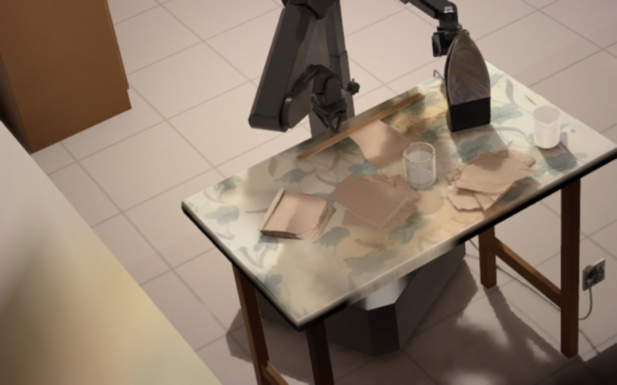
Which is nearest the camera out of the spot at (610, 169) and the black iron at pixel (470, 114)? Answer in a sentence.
I'd say the black iron at pixel (470, 114).
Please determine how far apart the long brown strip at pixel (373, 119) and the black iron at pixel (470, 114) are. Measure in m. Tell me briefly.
Best guess: 0.29 metres.
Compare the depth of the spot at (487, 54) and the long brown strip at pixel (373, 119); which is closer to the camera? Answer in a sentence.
Pretty sure it's the long brown strip at pixel (373, 119).
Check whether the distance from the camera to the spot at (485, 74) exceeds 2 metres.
yes
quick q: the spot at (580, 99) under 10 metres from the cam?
yes
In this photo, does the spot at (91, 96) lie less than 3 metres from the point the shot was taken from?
no
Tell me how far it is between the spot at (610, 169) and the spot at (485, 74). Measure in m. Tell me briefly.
~1.28 metres
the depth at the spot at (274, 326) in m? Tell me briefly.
4.43 metres, roughly.
